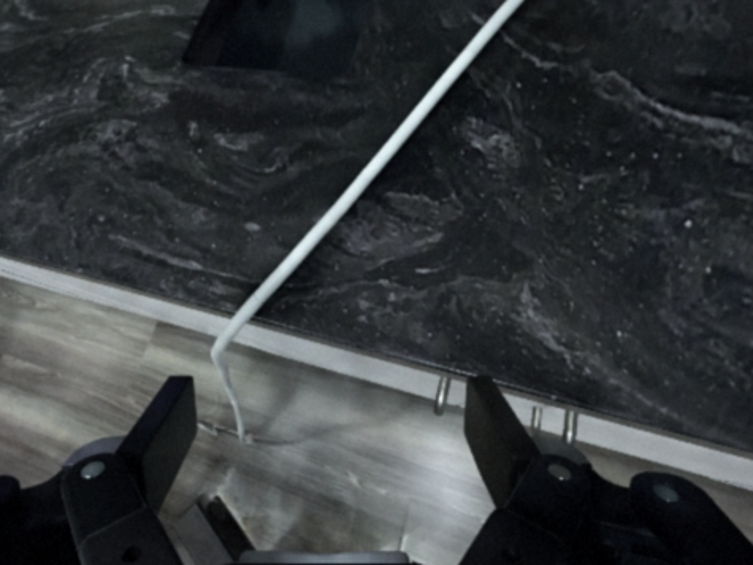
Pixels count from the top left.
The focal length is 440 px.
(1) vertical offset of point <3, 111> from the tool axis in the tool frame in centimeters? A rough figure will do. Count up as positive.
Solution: +11
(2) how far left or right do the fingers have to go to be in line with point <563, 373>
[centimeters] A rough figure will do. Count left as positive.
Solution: -12
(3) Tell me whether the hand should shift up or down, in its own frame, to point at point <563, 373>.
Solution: down
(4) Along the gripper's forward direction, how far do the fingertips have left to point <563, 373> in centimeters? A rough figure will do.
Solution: 6
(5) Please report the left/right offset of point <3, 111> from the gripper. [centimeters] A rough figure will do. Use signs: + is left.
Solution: +29
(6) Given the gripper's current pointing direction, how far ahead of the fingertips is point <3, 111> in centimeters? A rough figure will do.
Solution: 26
